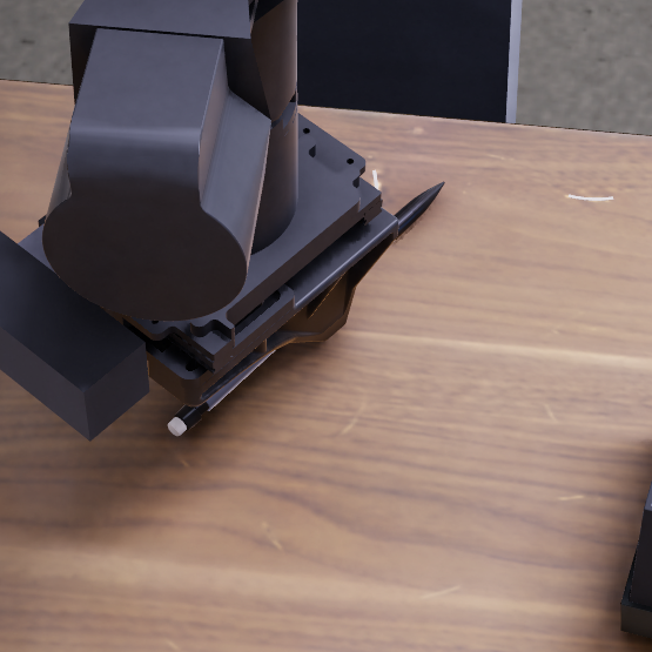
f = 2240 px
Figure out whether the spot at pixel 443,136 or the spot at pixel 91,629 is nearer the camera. The spot at pixel 91,629.
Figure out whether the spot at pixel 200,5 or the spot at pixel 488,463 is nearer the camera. The spot at pixel 200,5.
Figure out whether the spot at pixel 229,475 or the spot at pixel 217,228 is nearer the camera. The spot at pixel 217,228.
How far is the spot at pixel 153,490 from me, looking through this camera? 0.794 metres.
